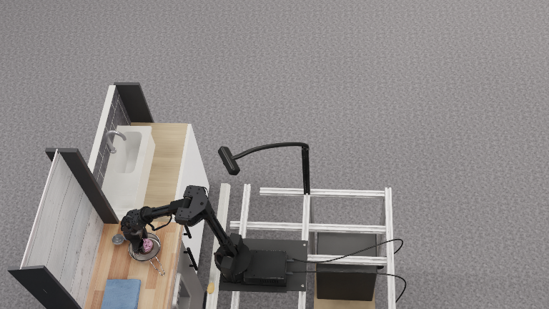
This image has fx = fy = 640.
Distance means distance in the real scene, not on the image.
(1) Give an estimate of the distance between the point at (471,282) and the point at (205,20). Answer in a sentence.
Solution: The real-world distance between the point at (471,282) and the point at (205,20) is approximately 1.9 m.
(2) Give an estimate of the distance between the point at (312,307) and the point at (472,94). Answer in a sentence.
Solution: Measured point to point, the point at (312,307) and the point at (472,94) are 1.3 m apart.
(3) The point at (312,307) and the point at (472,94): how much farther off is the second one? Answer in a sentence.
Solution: The range offset of the point at (472,94) beyond the point at (312,307) is 0.5 m.
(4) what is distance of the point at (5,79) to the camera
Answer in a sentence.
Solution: The distance between the lens and the point at (5,79) is 3.2 m.
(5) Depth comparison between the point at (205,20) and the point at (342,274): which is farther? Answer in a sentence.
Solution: Seen from the camera, of the point at (205,20) and the point at (342,274) the further one is the point at (205,20).
